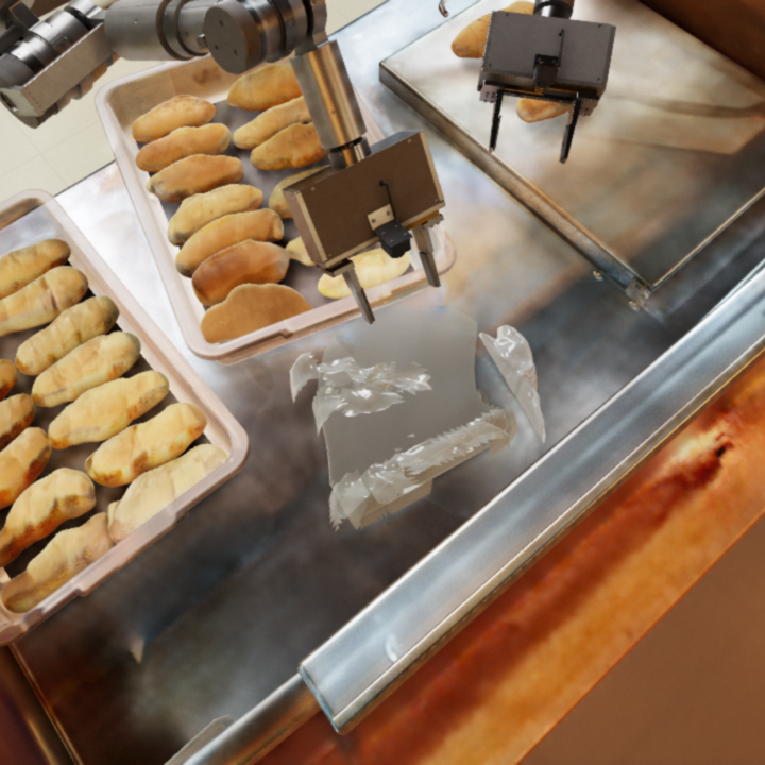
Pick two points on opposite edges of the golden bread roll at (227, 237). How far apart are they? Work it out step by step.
True size ≈ 15.5 cm
Endpoints: (175, 260), (279, 216)
Apparent size = √((279 − 175)² + (260 − 216)²) = 113 px
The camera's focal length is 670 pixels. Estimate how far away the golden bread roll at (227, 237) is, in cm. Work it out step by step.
Depth = focal length × true size ÷ apparent size = 670 × 15.5 ÷ 113 = 91.9 cm
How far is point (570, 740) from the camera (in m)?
1.497
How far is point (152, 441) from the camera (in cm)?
79.3
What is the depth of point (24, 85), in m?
0.705
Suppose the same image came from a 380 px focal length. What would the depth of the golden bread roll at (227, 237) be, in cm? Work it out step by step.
Depth = focal length × true size ÷ apparent size = 380 × 15.5 ÷ 113 = 52.1 cm
